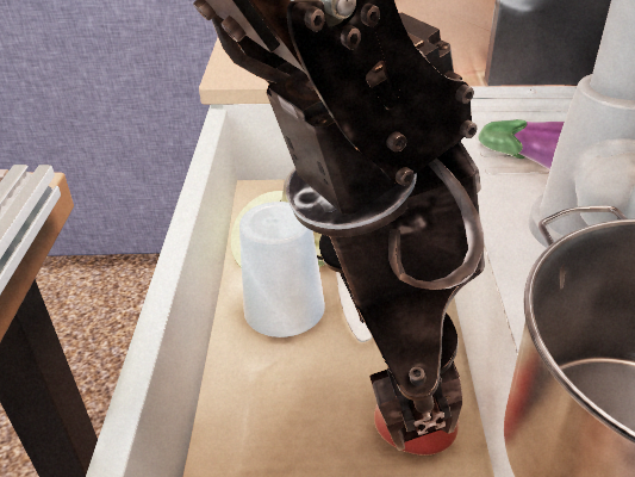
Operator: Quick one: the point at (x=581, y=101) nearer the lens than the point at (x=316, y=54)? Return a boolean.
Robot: false
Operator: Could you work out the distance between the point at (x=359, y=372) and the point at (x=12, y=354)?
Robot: I'd say 22.5 cm.
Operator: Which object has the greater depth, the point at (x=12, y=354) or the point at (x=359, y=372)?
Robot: The point at (x=12, y=354) is further.
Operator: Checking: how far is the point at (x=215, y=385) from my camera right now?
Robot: About 33.4 cm.
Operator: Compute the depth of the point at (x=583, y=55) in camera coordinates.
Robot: Roughly 40.6 cm.
